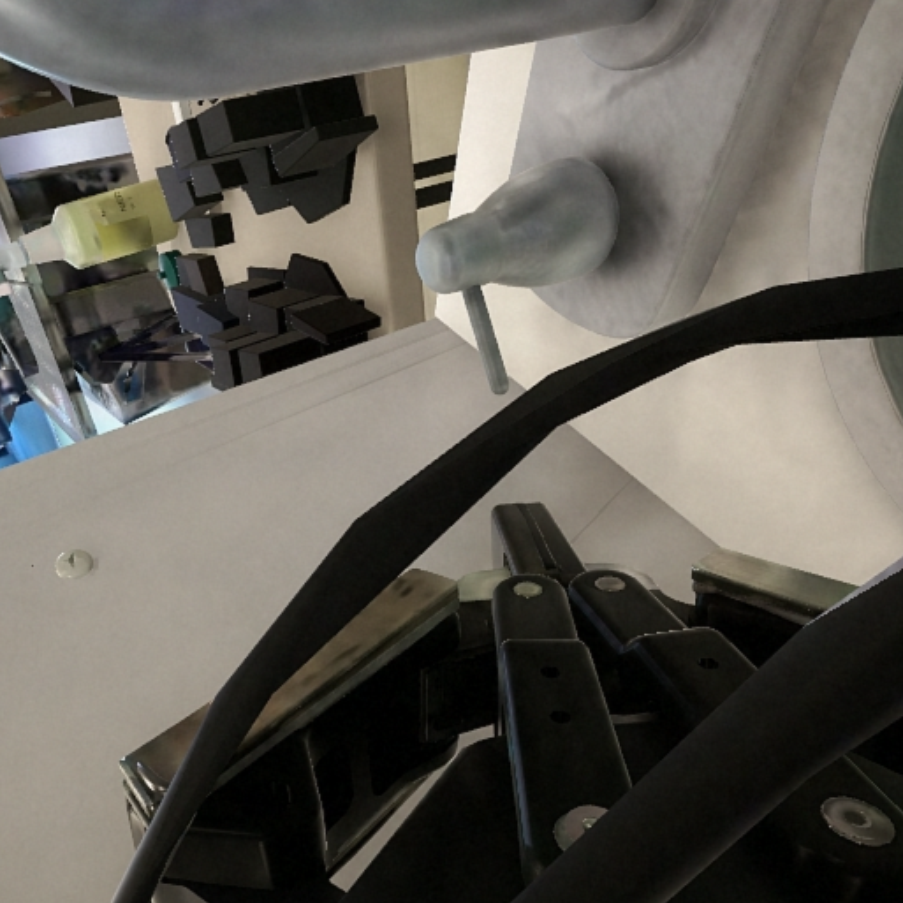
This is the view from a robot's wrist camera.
Gripper needs to face pixel (738,53). What's the shift across and up/down in mm? Digits only. Use signs: + is left and up.
Answer:
-38, +94
i need the depth for pixel (657,169)
(in mm) Digits only.
Answer:
171
Suppose you drive the end effector forward by 10 millimeters. Would you still come up short of pixel (680,168)?
Answer:
yes
